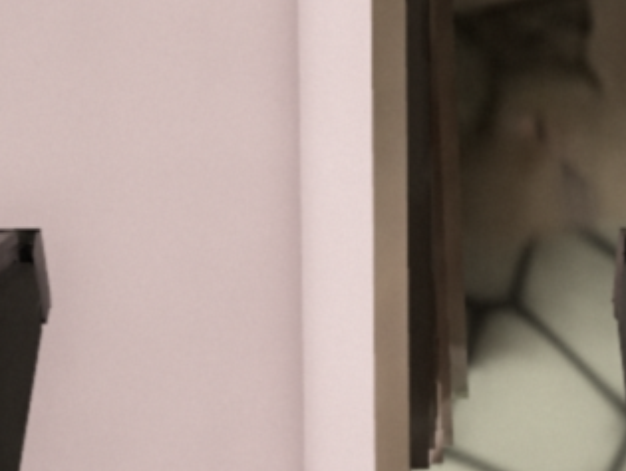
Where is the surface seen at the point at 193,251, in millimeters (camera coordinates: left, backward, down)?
(10, -123, 1)

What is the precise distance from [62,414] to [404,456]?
3.0 cm

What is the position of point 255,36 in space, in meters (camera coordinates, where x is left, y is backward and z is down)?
(0.005, -0.120, -0.016)

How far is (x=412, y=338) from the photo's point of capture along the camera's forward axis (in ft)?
0.497

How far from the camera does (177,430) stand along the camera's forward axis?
124 millimetres

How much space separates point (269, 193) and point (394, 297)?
15 millimetres

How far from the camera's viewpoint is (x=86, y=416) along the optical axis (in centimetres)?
12.5

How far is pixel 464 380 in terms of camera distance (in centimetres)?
20.3

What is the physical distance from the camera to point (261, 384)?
4.84 inches

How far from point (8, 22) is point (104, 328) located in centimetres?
2.6

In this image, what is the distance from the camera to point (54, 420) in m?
0.126

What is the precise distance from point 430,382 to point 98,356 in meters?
0.046

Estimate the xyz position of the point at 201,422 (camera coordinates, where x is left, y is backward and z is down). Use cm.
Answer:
(0.9, -12.4, 1.5)

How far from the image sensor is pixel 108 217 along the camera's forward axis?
0.123 metres

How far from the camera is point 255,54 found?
120mm

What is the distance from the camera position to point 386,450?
0.114m

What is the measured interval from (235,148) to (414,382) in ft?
0.136
